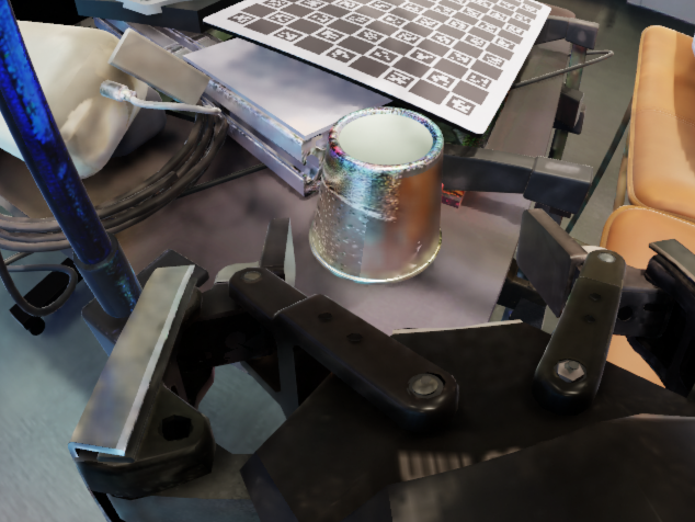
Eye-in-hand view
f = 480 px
For this frame, decide whether the end effector is aligned with the metal container @ 369,223 to within 1 centimeter.
No.
For this frame, decide whether the end effector is aligned with the spot at 387,265 to within 1.9 centimeters.
No.
Find the gripper displacement, left-right and up-down in the camera view, that aligns it with the spot at 184,68. [centimeters] Roughly is fine.
In its own frame, the gripper should go toward the spot at 184,68 by 11 centimeters to the left and 4 centimeters up.
From the fingertips, how far forward (along the gripper axis) is the metal container @ 369,223 (centimeters)? Roughly is fine.
The approach-axis offset between the TCP and the metal container @ 369,223 is 5 centimeters.
How much farther forward along the tool axis is the spot at 387,265 than the fingertips (centimeters)? Roughly is fine.
Projected onto the approach axis, the distance from the fingertips to the spot at 387,265 comes to 5 centimeters.
Need depth of the spot at 184,68 from the camera. [centimeters] Roughly is fine.
The depth at the spot at 184,68 is 29 centimeters.
